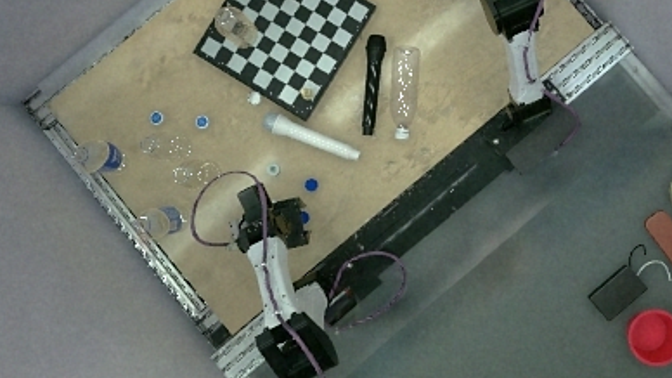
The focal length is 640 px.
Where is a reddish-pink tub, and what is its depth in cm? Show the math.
Position in the image: (645, 332)
Endpoints: (655, 309), (655, 365)
Apparent size = 365 - 309 = 56 px
Actual size ≈ 12.2 cm
Depth = focal length · actual size / apparent size = 640 · 12.2 / 56 = 139.4 cm
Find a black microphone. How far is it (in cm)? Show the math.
Position in the image: (374, 65)
Endpoints: (371, 134), (376, 34)
Apparent size = √((376 - 371)² + (134 - 34)²) = 100 px
Actual size ≈ 22.8 cm
Depth = focal length · actual size / apparent size = 640 · 22.8 / 100 = 145.9 cm
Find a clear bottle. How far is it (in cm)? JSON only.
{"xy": [94, 151], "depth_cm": 130.2}
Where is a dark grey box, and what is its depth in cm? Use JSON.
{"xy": [608, 300], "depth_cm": 142.7}
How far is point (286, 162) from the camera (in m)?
1.492
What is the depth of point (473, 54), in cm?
149.8
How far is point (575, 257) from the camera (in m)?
1.459
